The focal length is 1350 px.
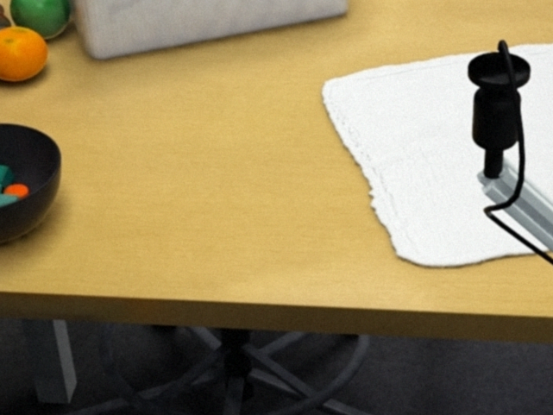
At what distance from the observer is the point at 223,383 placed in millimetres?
2735

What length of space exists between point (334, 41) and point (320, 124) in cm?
20.4

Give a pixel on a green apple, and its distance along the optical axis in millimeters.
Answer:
(35, 13), 1791 millimeters

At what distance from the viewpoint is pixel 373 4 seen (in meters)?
1.886

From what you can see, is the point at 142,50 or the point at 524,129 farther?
the point at 142,50

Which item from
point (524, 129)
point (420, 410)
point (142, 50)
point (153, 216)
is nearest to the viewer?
point (153, 216)

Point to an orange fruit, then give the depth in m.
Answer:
[20,47], 1.718 m

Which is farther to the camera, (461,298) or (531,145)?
(531,145)

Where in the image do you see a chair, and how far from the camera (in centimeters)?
(229, 348), 250.7 centimeters

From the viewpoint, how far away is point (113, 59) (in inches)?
70.51

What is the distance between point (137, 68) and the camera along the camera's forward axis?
1.770 metres

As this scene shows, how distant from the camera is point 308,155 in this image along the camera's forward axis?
1.588 meters

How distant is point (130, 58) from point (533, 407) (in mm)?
1237

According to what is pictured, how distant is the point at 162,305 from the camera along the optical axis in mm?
1394

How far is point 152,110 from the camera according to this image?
5.532ft

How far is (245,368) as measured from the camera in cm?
254.6

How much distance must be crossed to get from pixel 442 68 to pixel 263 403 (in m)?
1.134

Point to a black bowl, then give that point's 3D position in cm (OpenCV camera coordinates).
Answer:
[8, 143], at (-30.4, -7.2, 155.6)

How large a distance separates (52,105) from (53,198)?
0.261 m

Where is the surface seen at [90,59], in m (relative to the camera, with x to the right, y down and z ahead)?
(-0.244, -0.194, 1.795)

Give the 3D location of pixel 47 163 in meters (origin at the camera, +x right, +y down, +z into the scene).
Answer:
(-0.257, -0.049, 1.537)
